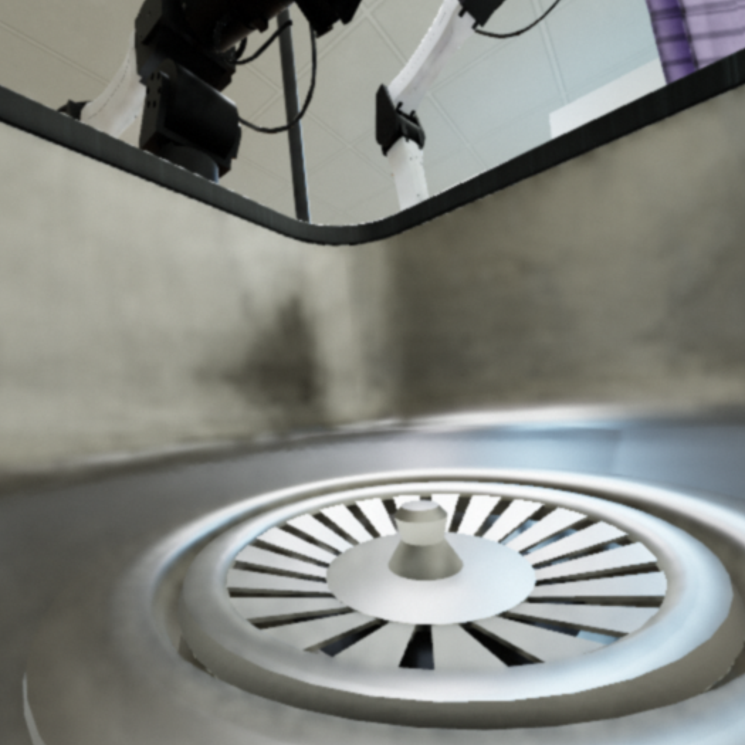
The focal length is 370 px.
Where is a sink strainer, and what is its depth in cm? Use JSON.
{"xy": [650, 661], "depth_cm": 3.6}
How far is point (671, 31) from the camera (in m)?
0.397
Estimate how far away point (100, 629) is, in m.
0.044
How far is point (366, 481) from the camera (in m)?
0.130
